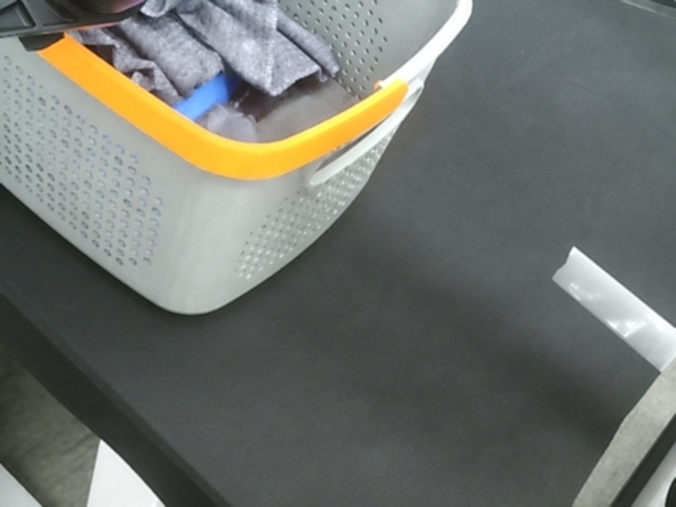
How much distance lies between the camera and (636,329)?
0.79m

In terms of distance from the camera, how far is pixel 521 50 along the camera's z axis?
97.0 cm

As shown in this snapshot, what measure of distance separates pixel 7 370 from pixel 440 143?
2.777ft

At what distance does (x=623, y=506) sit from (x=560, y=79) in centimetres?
56.0

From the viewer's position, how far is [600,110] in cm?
94.9

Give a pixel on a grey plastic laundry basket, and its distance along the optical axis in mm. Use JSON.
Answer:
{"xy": [217, 224], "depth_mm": 584}

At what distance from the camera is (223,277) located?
63.9 centimetres

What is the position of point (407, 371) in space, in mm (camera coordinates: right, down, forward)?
(50, 86, 707)

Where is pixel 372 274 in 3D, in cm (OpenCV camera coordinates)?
(2.7, 1.6, 75.0)

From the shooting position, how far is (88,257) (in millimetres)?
687

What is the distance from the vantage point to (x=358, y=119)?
57.0 centimetres

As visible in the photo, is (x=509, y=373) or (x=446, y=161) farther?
(x=446, y=161)

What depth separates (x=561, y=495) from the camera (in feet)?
2.24

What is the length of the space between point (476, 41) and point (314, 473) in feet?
1.64

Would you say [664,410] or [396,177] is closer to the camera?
[396,177]

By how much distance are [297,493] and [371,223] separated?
24.2 cm

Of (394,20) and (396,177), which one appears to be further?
(396,177)

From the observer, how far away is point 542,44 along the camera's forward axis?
985mm
